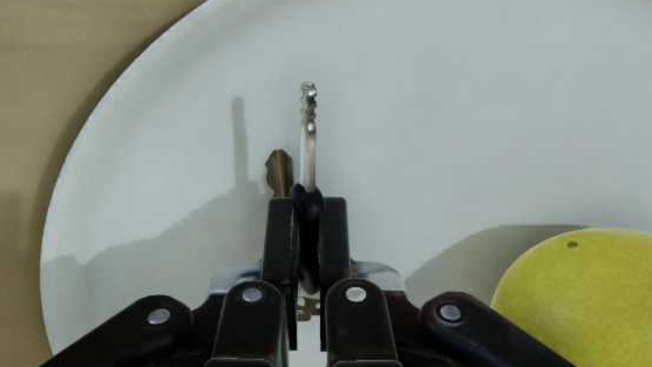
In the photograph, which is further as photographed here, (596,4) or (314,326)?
(314,326)

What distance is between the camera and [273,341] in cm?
11.3

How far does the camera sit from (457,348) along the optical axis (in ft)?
0.37

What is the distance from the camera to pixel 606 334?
5.95 inches

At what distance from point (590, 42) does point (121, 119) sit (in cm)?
13.1

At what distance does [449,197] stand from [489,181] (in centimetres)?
1.3

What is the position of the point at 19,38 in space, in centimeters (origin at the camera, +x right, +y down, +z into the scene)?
(-8.8, -4.2, 17.5)

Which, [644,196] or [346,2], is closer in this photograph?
[346,2]

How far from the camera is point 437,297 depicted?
12.3cm

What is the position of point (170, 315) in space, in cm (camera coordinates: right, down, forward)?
(-3.0, 2.6, 11.9)

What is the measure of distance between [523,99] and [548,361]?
89mm

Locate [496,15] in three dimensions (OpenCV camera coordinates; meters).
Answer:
(0.046, -0.045, 0.165)

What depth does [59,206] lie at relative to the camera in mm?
179

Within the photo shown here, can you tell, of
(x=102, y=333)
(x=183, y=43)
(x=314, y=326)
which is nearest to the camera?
(x=102, y=333)

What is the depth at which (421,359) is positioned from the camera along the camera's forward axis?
119 millimetres

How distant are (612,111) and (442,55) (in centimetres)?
5.3

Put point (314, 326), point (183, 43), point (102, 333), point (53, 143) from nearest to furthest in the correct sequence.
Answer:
point (102, 333) < point (183, 43) < point (53, 143) < point (314, 326)

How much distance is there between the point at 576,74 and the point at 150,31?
12.0cm

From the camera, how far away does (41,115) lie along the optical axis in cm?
18.7

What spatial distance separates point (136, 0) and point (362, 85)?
0.220ft

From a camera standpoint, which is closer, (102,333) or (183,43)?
(102,333)

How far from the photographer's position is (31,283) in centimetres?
21.7

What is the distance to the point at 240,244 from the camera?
0.659 feet
